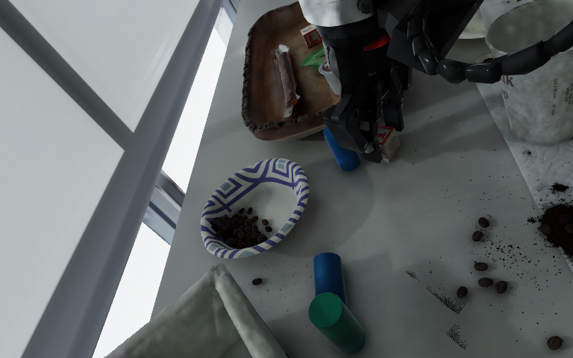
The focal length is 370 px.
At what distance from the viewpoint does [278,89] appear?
0.652 meters

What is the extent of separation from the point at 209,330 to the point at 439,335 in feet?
0.658

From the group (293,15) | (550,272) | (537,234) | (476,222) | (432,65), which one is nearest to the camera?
(432,65)

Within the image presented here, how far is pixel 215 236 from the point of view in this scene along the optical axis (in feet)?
1.483

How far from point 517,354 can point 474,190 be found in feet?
0.512

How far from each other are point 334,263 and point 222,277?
10.8 centimetres

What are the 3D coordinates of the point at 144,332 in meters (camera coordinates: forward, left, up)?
(0.315, 0.121, -0.131)

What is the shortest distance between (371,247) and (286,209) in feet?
0.421

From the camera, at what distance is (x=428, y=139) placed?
44.1 centimetres

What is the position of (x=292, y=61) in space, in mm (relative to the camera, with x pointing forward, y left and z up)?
(703, -11, 224)

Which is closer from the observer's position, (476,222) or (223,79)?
(476,222)

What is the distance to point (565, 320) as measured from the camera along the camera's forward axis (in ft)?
0.874

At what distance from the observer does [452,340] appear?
28.9 cm

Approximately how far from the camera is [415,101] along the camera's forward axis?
49.8 cm

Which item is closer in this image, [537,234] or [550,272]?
[550,272]

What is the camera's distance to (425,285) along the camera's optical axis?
0.327 metres

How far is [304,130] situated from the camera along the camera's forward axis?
0.496m
